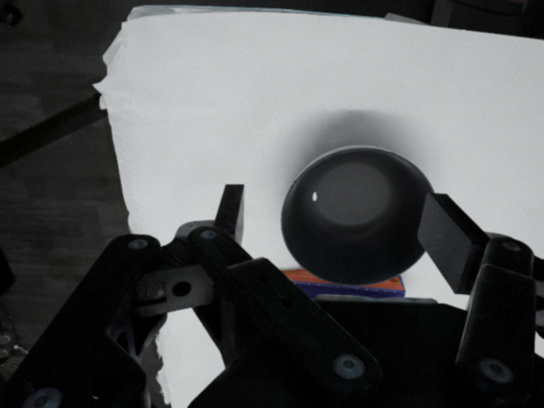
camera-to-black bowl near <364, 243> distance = 0.494 m
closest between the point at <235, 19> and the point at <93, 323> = The point at <93, 323>
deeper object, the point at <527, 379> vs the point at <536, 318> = The point at <536, 318>
